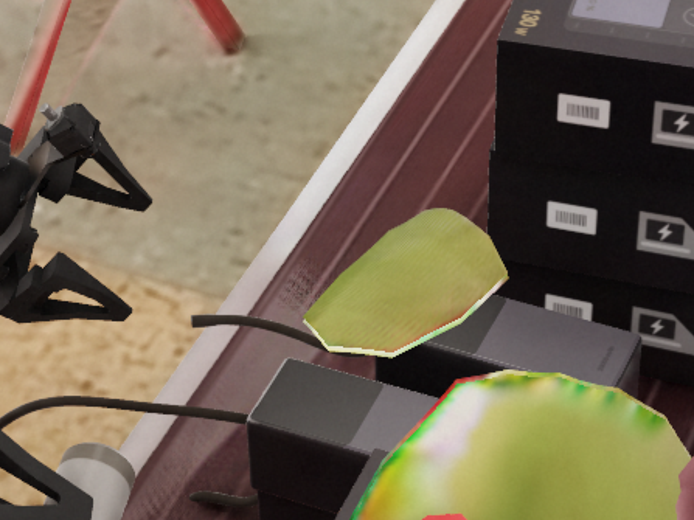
The z-distance from the camera to pixel (396, 432) is 1147 mm.
In this photo, of pixel (427, 224) and pixel (315, 503), the more distant one is pixel (315, 503).
The grey power bank at (301, 421) appears at a camera distance of 1154 mm.
The Euclidean distance from the grey power bank at (301, 421) to pixel (315, 503) measures 47 mm.
The estimated depth of pixel (132, 193) from the camera is 1691 mm.
